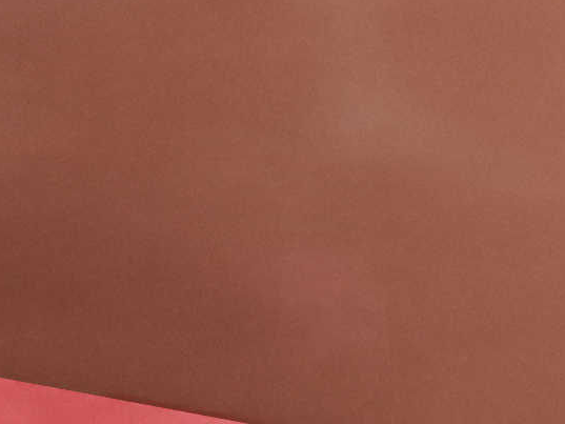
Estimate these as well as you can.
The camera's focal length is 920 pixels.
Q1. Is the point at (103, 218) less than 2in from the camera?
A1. Yes

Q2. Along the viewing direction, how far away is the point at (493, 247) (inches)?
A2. 1.2in

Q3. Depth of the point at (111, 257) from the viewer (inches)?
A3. 1.3in

